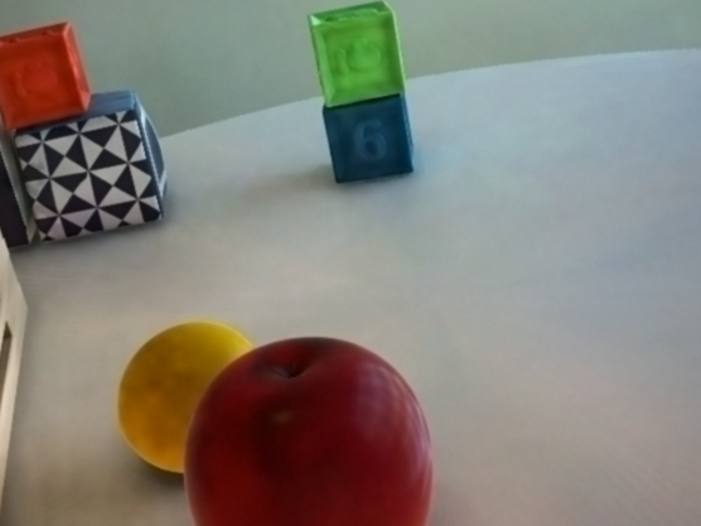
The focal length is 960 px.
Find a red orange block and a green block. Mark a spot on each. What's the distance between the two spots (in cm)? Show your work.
Red orange block: at (37, 95), depth: about 62.5 cm
Green block: at (344, 34), depth: about 61.5 cm
Difference across the image: about 20.4 cm
Depth difference = 62.5 - 61.5 = 1.0 cm
Total distance = sqrt(difference across the image^2 + depth difference^2) = sqrt(20.4^2 + 1.0^2) = 20.4 cm
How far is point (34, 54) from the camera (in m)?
0.616
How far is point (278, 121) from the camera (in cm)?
84.2
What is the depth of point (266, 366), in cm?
28.6
